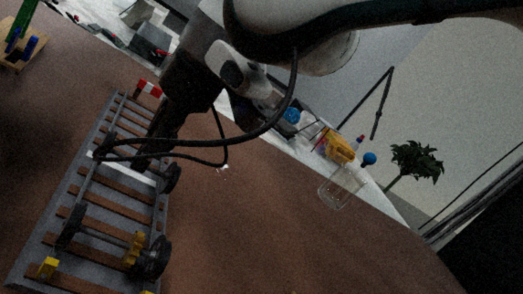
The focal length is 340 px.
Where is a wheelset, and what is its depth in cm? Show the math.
Location: (157, 266)
Edges: (63, 221), (167, 265)
Size in the image = sqrt((167 - 63)**2 + (265 - 221)**2) = 113 px
Physical size ~ 11.9 cm
Depth = focal length * physical size / size in the image = 340 * 11.9 / 113 = 35.8 cm
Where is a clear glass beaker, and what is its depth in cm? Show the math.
Location: (335, 191)
Edges: (330, 176), (352, 198)
Size in the image = sqrt((352 - 330)**2 + (198 - 176)**2) = 31 px
Physical size ~ 8.7 cm
Depth = focal length * physical size / size in the image = 340 * 8.7 / 31 = 95.4 cm
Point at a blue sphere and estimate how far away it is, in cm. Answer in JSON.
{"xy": [371, 158], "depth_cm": 90.5}
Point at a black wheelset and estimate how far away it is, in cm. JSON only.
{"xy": [164, 183], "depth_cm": 50.3}
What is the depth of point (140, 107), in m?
0.775
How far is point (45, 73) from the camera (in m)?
0.669
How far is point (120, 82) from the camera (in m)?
0.840
